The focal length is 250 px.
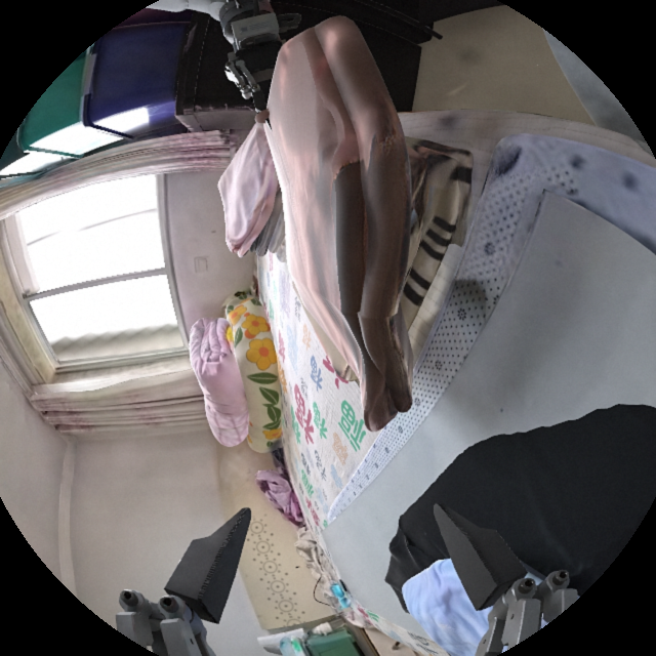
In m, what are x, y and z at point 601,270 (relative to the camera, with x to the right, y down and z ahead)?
(0.140, -0.030, 0.073)

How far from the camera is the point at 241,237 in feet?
1.935

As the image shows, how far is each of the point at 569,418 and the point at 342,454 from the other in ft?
1.524

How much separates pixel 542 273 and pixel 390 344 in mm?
107

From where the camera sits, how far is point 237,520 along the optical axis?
0.082m

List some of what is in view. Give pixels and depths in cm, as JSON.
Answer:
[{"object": "pink folded quilt", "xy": [229, 399], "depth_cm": 107.4}, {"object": "floral folded quilt", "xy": [245, 316], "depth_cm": 115.8}, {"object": "grey board", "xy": [557, 371], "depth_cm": 10.6}, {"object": "beige crumpled cloth", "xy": [303, 536], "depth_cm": 113.1}, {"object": "striped folded garment", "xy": [441, 206], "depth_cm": 18.1}]

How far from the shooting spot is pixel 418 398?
0.247m

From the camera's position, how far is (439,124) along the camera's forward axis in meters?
0.164

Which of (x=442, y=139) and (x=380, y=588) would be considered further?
(x=380, y=588)

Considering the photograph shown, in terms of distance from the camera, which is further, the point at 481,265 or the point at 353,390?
the point at 353,390

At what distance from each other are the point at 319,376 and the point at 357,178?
1.493ft

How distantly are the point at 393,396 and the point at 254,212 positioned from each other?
1.624ft

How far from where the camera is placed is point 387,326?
14.7cm

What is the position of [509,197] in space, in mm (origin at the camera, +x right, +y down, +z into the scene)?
(118, -85, 120)

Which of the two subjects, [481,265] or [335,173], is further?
[481,265]

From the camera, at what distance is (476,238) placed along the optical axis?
0.155 metres

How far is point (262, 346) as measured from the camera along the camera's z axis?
1.059 m

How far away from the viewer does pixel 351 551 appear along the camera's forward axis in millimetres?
544
